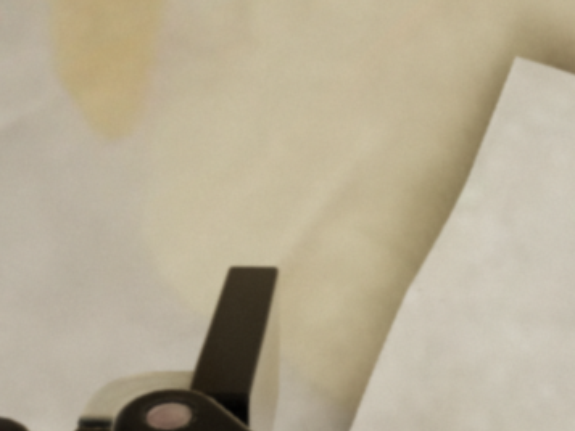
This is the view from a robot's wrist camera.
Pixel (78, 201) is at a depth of 8.0 in.
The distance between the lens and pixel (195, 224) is 8.2 in.
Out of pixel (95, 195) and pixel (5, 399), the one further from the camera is pixel (5, 399).
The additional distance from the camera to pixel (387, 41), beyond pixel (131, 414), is 3.1 in.
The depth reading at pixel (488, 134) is 7.4 in.
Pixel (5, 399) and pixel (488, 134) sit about 4.7 in from each other.
